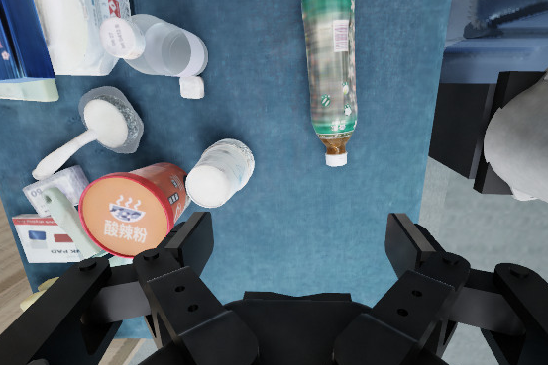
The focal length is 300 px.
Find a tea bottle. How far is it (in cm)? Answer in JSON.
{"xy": [328, 78], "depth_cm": 36.8}
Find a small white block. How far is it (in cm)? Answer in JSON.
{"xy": [194, 84], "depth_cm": 40.8}
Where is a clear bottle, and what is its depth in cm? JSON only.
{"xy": [184, 55], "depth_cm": 33.7}
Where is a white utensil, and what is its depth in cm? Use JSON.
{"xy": [111, 124], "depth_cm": 42.0}
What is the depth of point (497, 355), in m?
0.091
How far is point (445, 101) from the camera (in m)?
0.545
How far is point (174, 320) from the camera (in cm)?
6.9
